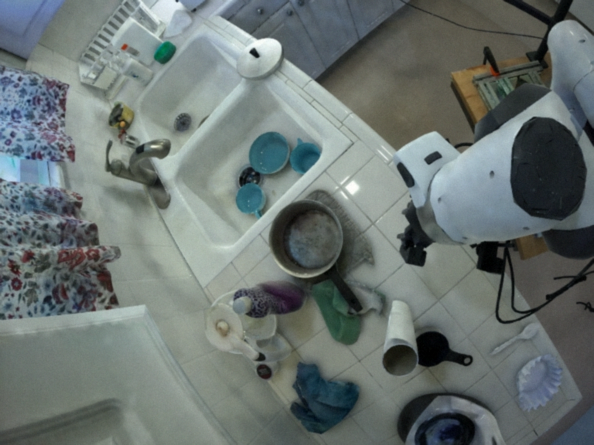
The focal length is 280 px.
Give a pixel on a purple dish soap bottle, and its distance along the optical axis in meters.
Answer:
[258,297], 0.471 meters

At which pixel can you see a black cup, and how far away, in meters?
[426, 345], 0.533 meters

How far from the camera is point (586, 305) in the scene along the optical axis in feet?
3.139

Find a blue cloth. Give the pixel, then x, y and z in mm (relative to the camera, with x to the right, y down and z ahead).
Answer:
[338, 401], at (93, 401, 545)

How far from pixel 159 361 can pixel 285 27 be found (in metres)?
1.427

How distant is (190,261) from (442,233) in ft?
2.283

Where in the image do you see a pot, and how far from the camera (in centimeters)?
(320, 241), 63.5 centimeters

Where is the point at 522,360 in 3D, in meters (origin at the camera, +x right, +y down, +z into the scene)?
(0.508, 0.311, 0.444)

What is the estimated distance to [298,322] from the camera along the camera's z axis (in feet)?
2.117

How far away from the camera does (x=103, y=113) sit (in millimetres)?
978

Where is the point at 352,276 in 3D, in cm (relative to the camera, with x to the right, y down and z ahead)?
(12.2, 11.9, 61.3)

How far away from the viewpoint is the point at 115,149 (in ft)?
2.919

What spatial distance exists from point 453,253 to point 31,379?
25.67 inches

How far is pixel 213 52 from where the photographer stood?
99.4cm

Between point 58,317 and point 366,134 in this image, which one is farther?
point 366,134

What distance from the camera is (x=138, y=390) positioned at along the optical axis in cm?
13.4

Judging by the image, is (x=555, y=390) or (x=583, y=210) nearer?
(x=583, y=210)

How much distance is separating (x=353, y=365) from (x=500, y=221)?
1.766 ft

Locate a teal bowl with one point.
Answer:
(263,150)

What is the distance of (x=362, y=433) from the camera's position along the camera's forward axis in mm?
554

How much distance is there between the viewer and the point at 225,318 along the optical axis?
559 mm

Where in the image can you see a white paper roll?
[404,352]

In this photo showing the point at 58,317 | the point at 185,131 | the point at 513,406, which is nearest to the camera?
the point at 58,317
